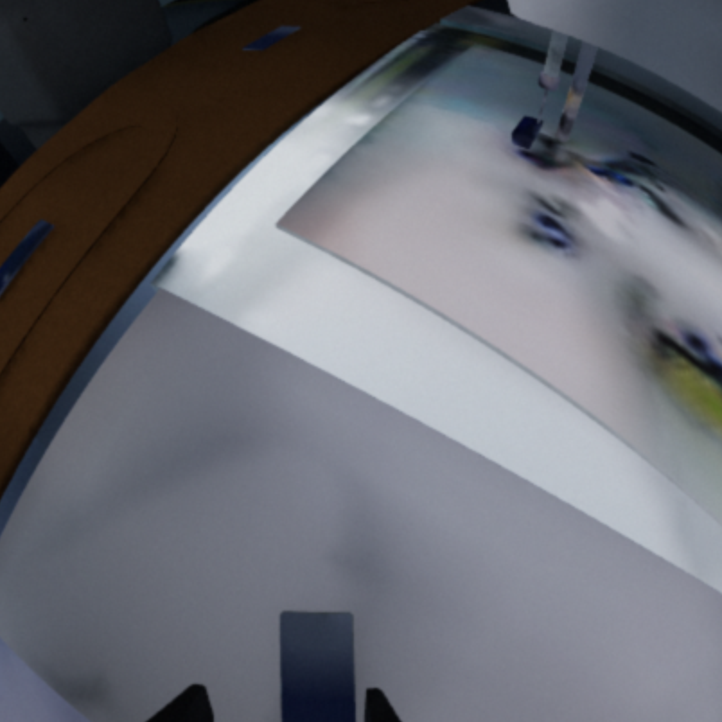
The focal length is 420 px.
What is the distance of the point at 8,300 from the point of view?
0.181 m

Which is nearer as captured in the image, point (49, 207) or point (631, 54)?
point (631, 54)

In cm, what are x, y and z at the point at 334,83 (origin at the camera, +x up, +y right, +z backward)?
(18.9, -1.5, -24.3)

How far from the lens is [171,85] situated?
270 millimetres

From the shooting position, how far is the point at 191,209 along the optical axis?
194 mm

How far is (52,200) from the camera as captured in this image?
216 mm

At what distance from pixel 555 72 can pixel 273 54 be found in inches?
9.02

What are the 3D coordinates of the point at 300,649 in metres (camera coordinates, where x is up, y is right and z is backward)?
(-0.084, -0.017, -0.101)

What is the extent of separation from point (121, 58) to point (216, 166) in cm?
32.4

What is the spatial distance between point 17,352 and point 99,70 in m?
0.365

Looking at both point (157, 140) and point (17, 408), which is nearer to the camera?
point (17, 408)

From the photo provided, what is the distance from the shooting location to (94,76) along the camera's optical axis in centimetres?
31.6

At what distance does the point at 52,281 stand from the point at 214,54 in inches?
10.16

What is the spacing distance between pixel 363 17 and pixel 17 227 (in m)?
0.348

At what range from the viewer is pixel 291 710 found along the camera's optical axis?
9.2cm

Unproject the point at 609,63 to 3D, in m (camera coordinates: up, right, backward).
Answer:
(0.265, 0.216, -0.259)

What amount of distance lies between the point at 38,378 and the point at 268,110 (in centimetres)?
20.4

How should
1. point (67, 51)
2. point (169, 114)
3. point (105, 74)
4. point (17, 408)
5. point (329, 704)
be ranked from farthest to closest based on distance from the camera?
1. point (105, 74)
2. point (67, 51)
3. point (169, 114)
4. point (17, 408)
5. point (329, 704)

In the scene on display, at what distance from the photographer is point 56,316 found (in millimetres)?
169

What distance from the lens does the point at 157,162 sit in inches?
8.37

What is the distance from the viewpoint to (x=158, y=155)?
0.216 metres

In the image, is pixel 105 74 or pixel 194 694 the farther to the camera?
pixel 105 74

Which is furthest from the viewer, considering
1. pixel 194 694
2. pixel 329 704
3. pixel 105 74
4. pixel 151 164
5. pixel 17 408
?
pixel 105 74
